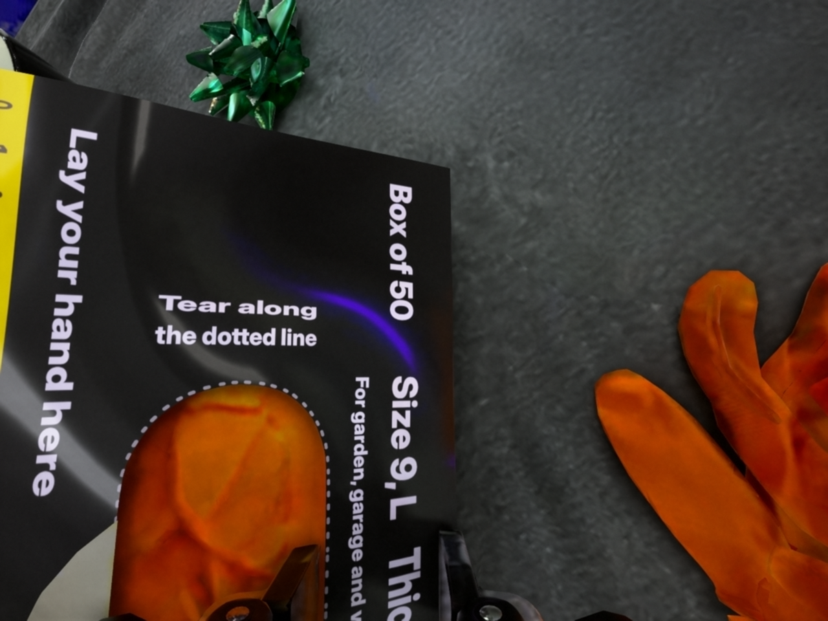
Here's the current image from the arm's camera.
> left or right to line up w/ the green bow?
Left
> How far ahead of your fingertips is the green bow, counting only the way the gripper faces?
Approximately 52 millimetres
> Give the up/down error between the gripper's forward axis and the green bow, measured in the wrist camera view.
Up 202 millimetres
